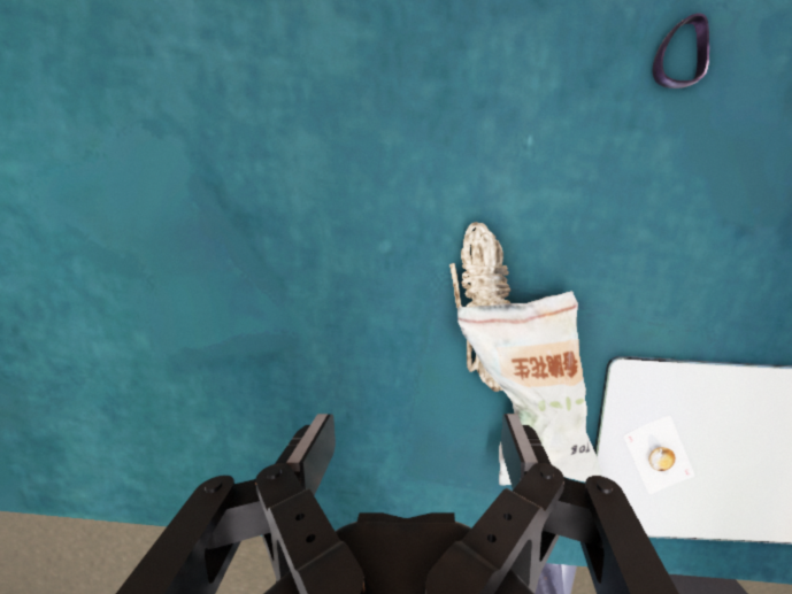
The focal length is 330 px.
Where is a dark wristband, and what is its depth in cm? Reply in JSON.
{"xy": [662, 79], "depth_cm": 30.8}
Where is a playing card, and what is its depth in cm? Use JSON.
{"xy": [641, 447], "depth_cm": 37.9}
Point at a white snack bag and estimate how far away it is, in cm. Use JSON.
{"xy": [497, 333], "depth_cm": 31.0}
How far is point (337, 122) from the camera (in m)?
0.321
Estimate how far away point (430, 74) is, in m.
0.314
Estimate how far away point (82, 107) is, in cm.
31.8
